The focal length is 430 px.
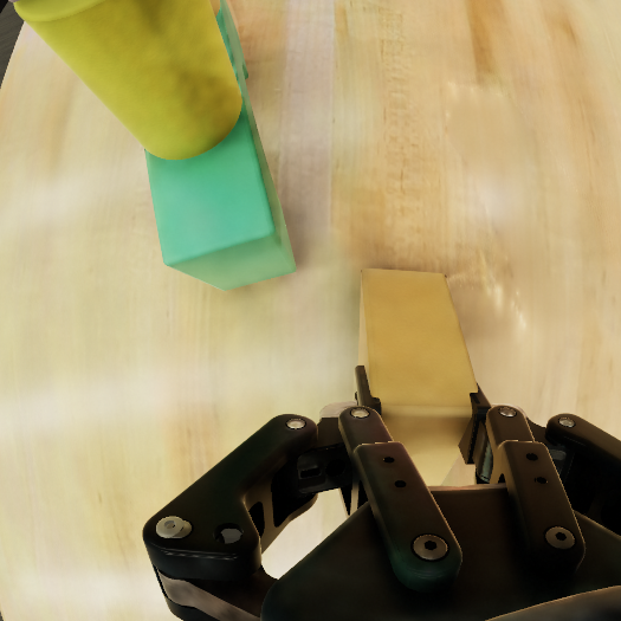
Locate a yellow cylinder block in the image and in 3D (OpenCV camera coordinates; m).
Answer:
[130, 60], at (-0.039, -0.056, 0.078)

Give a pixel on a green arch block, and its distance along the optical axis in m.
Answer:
[204,198], 0.131 m

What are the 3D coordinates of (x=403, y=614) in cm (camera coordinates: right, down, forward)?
(1.5, 4.7, 5.5)

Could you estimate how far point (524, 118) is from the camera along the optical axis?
0.670 feet

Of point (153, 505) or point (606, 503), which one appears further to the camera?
point (153, 505)

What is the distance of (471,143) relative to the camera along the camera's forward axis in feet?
0.670

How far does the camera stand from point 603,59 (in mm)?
205

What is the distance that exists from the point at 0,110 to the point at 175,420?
24.7cm

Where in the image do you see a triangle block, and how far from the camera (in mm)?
(401, 344), 150 mm

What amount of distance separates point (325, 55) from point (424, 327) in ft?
0.533

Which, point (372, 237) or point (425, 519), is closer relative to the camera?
point (425, 519)

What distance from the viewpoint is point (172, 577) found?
69mm

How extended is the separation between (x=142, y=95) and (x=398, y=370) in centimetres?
11.2

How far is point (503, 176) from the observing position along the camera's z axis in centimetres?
20.2

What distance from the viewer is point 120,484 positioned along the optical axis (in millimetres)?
200

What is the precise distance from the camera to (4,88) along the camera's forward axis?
226 mm

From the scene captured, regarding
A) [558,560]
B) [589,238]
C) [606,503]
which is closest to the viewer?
[558,560]

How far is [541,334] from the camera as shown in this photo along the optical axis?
0.640 feet

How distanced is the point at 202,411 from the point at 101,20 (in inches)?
6.84

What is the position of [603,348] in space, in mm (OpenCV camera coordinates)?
(156, 16, 193)
